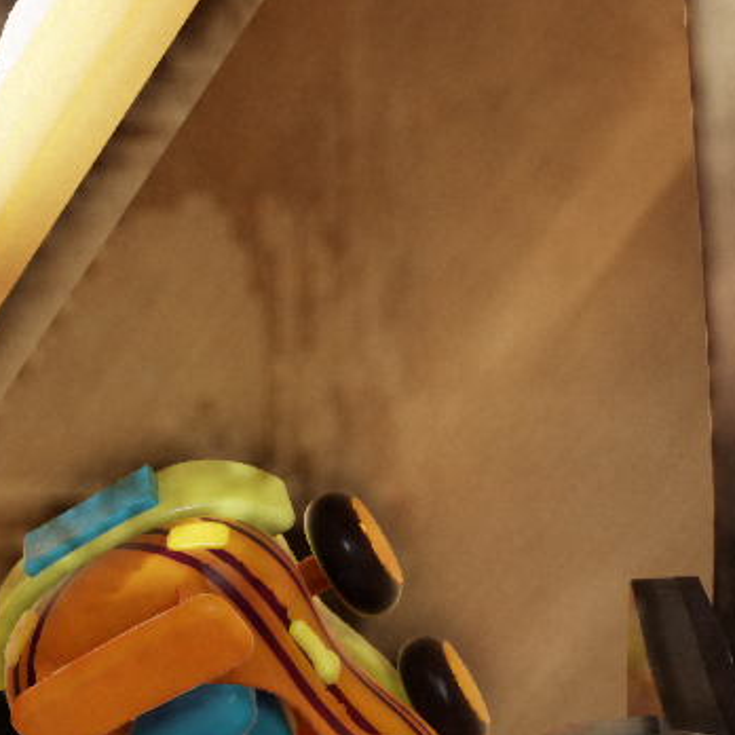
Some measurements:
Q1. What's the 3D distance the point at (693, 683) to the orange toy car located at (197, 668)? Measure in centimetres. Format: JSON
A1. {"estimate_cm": 19.0}

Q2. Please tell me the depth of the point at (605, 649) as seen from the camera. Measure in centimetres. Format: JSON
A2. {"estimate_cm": 40.3}

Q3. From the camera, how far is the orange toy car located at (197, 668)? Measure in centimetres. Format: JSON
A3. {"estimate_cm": 32.2}

